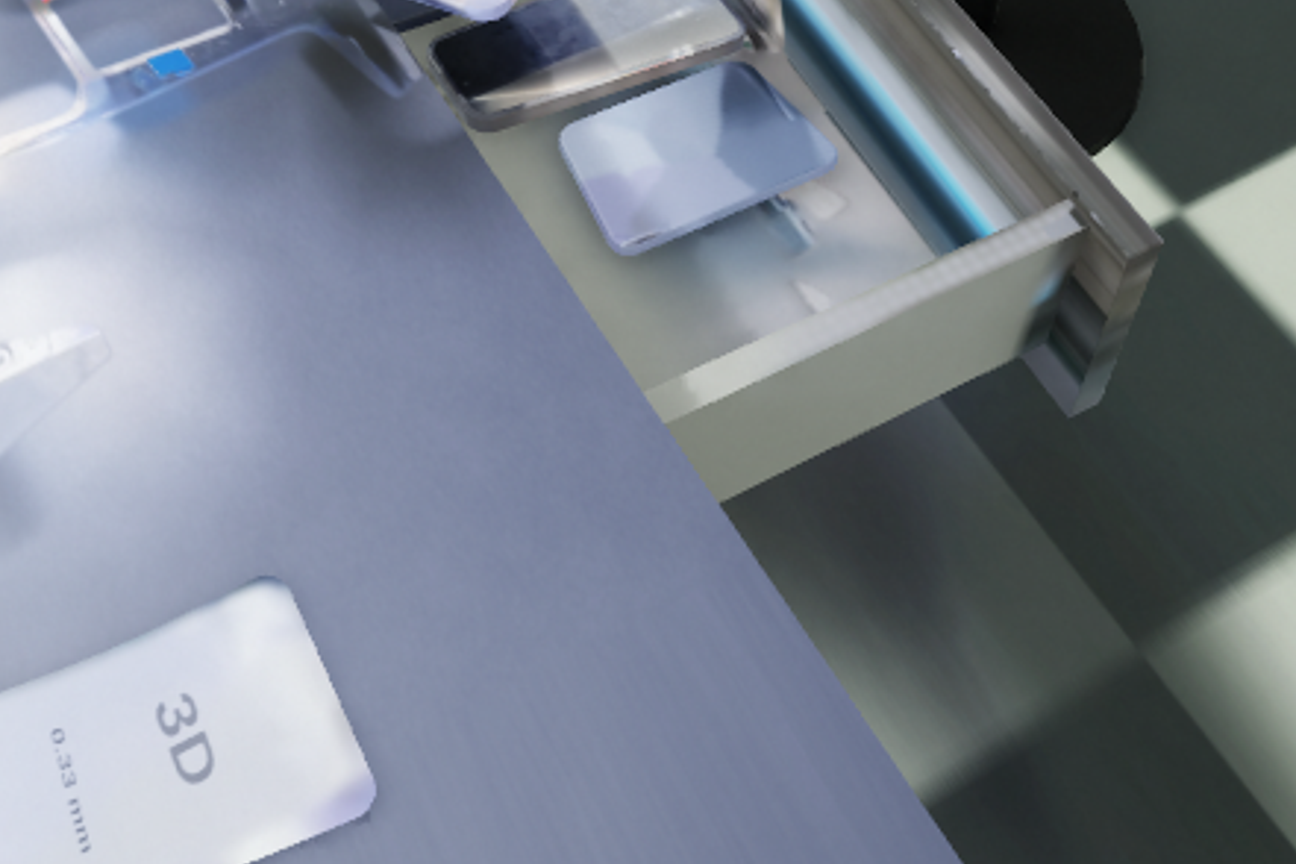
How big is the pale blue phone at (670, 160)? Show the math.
Physical size ≈ 12.5 cm
Opposite edges: (585, 197), (796, 107)
Apparent size = √((796 − 585)² + (197 − 107)²) = 229 px
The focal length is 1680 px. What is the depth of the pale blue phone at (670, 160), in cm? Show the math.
Distance from the camera = focal length × physical size / apparent size = 1680 × 12.5 / 229 = 91.7 cm
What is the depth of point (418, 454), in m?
0.620
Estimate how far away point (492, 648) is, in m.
0.577
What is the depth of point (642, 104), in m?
0.884
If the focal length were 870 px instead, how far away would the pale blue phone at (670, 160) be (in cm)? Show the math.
Distance from the camera = focal length × physical size / apparent size = 870 × 12.5 / 229 = 47.5 cm
